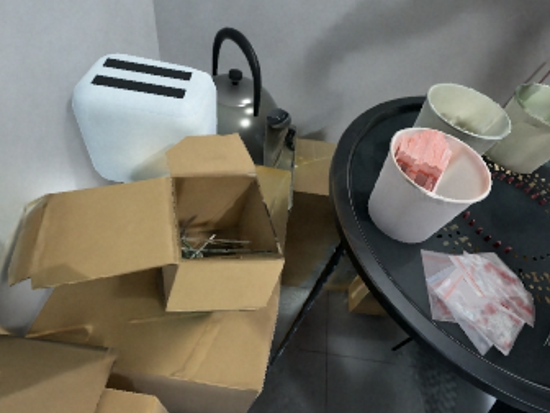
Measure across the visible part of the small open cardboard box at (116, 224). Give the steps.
True size ≈ 25.0 cm
Endpoints: (21, 226), (271, 221)
Apparent size = √((271 - 21)² + (226 - 221)²) = 250 px
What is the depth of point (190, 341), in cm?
38.7
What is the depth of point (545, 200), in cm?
45.6
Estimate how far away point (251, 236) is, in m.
0.42
